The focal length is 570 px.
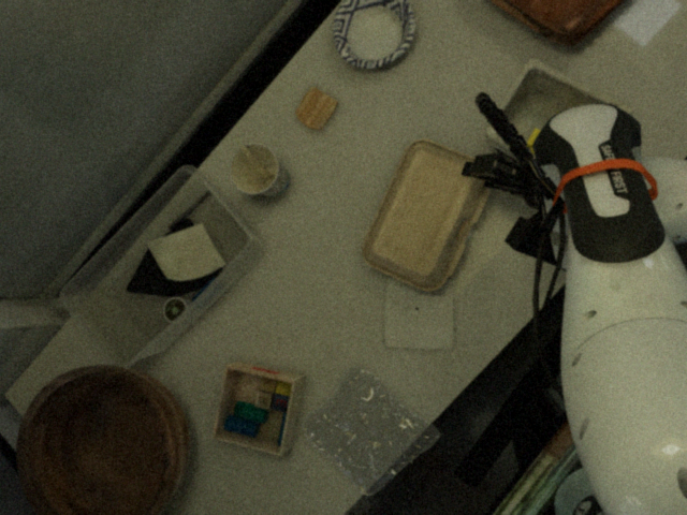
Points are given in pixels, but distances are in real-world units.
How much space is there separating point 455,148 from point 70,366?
87.2cm

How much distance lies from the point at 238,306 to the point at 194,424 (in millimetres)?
242

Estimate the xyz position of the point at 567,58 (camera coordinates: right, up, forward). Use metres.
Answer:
(0.390, 0.347, 0.985)

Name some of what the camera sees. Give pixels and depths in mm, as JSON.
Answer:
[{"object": "small wooden box", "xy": [233, 388], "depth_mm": 1067}, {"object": "clear plastic bag", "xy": [360, 445], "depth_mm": 999}, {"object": "beige takeout container", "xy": [434, 239], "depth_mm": 949}, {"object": "wooden bowl", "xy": [102, 468], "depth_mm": 1104}, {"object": "patterned bowl", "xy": [368, 24], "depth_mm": 1066}, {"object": "clear plastic bin", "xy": [110, 271], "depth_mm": 1109}]

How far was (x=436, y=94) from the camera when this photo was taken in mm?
1032

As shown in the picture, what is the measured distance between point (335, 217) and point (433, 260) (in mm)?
216

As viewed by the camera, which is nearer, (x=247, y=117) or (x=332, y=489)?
(x=332, y=489)

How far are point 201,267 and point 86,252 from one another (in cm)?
28.1

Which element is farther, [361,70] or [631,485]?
[361,70]

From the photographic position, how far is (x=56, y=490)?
103.6 centimetres

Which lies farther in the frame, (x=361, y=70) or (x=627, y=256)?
(x=361, y=70)

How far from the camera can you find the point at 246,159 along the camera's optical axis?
3.356 ft

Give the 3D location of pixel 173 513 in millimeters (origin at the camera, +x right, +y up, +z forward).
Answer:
(-325, -489, 1100)

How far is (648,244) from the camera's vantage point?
15.40 inches

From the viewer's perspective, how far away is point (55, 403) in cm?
104.1

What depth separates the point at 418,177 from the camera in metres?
0.961

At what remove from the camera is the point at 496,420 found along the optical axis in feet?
5.370

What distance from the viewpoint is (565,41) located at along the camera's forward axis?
0.928 m
